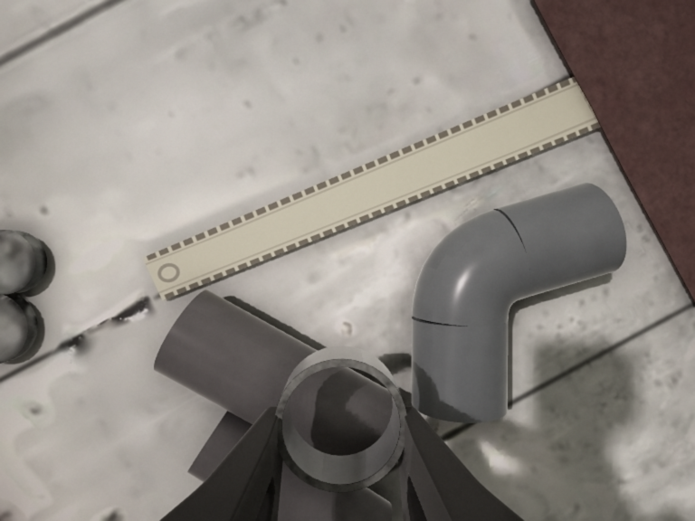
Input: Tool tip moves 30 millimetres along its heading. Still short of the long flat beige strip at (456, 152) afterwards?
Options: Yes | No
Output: Yes
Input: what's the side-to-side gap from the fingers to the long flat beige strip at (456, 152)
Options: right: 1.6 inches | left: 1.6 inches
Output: right: 1.6 inches
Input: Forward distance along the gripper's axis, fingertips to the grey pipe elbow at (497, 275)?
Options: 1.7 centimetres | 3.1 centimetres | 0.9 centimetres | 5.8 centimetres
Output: 3.1 centimetres
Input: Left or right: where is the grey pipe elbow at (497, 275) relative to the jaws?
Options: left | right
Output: right
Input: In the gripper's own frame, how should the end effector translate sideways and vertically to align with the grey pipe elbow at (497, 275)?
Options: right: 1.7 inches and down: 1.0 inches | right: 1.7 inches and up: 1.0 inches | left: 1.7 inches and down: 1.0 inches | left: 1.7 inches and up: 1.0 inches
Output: right: 1.7 inches and up: 1.0 inches
